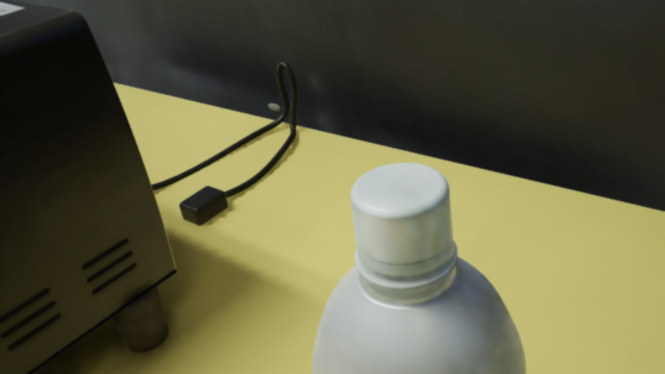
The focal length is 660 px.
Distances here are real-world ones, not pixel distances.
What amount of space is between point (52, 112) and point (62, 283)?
9.4cm

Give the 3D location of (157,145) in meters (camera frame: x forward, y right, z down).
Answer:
(0.676, -0.181, -0.042)

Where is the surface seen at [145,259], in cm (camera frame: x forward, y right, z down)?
(39.8, -11.4, 4.4)

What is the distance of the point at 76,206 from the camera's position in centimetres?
35.3

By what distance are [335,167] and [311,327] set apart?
0.662ft

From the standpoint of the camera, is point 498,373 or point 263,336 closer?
point 498,373

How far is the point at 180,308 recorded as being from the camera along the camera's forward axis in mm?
449

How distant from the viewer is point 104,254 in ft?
1.22

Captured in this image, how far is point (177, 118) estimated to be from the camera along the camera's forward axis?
730 mm

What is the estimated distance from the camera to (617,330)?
37.9cm

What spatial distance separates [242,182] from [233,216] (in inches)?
2.13

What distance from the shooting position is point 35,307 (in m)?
0.35

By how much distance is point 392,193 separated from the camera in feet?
0.55

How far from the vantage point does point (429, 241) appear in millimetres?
166

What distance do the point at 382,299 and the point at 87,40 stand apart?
24.4 cm

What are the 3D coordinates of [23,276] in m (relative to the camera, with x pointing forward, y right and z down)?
(0.339, -0.159, 0.046)

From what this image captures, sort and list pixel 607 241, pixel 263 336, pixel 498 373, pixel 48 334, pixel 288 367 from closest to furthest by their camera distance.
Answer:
1. pixel 498 373
2. pixel 48 334
3. pixel 288 367
4. pixel 263 336
5. pixel 607 241

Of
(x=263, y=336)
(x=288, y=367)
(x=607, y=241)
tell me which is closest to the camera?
(x=288, y=367)

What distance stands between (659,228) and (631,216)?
0.02 m

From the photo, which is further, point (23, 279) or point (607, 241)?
point (607, 241)

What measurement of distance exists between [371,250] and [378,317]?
0.76 inches

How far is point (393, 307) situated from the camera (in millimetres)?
175

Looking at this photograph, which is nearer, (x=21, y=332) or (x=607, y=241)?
(x=21, y=332)
